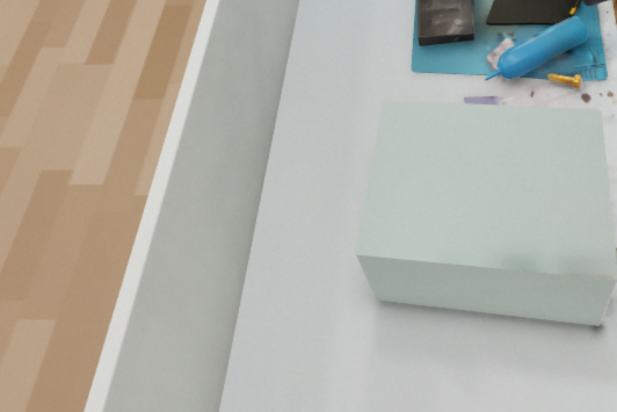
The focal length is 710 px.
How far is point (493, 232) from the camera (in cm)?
71.6
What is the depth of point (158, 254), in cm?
64.3
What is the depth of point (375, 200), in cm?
75.1
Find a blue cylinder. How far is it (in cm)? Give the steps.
Pixel: (524, 52)
Edge pixels: (485, 78), (584, 24)
Apparent size = √((584 − 485)² + (78 − 24)²) = 113 px
Actual size ≈ 16.0 cm
Distance = focal length × actual size / apparent size = 710 × 16.0 / 113 = 100.5 cm
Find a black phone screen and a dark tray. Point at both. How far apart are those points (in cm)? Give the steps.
Black phone screen: pixel (527, 14), depth ≈ 105.7 cm
Dark tray: pixel (441, 7), depth ≈ 108.6 cm
Difference across the image ≈ 12.7 cm
Depth difference = 108.6 − 105.7 = 2.9 cm
Straight-line distance = √(difference across the image² + depth difference²) = √(12.7² + 2.9²) = 13.0 cm
